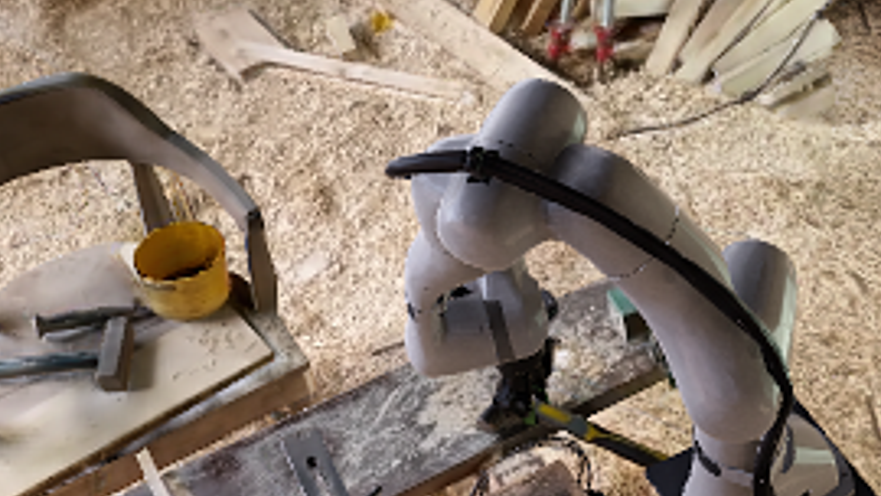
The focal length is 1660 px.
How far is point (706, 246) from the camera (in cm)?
178.6
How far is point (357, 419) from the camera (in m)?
2.399
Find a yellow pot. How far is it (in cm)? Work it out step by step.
Location: (187, 256)
Edge pixels: (174, 222), (189, 322)
Size in pixels = √((189 - 174)² + (322 - 222)²) = 101 px
Actual size ≈ 17.6 cm
Depth = focal length × actual size / size in pixels = 1660 × 17.6 / 101 = 289.3 cm
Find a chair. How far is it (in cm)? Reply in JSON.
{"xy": [76, 429], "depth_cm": 262.3}
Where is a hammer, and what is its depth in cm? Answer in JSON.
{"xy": [122, 341], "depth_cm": 270.1}
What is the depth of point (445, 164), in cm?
170.5
